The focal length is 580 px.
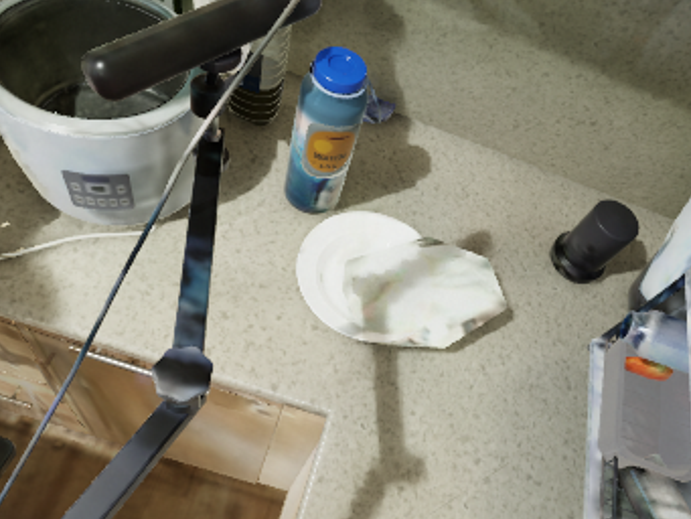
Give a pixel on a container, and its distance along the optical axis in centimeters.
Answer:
(653, 345), 74.9 centimeters

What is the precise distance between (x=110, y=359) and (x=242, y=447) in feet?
1.461

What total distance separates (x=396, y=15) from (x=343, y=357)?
56.9 centimetres

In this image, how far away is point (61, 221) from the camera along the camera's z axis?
0.880 metres

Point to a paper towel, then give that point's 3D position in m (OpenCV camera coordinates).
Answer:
(410, 274), at (0.101, 0.024, 0.886)

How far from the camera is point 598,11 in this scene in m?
0.858

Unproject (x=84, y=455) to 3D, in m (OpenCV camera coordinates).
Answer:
(-0.667, 0.505, 1.568)

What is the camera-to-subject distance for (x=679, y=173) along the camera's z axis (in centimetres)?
104.7

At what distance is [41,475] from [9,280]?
3.036 ft

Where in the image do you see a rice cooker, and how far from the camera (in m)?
(108, 159), 0.748 m

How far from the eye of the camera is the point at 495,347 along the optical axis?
2.978 feet

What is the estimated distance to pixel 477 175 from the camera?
1093 mm

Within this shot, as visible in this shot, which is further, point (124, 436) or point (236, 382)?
point (124, 436)

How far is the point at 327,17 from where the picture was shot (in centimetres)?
101.3

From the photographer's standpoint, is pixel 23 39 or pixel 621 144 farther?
pixel 621 144

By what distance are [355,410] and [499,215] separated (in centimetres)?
46.4

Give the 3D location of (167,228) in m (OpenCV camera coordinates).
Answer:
(-0.265, -0.047, 0.907)

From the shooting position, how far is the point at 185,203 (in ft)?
3.009

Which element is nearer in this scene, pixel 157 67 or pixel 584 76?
pixel 157 67

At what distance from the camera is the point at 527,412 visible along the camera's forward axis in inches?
33.86
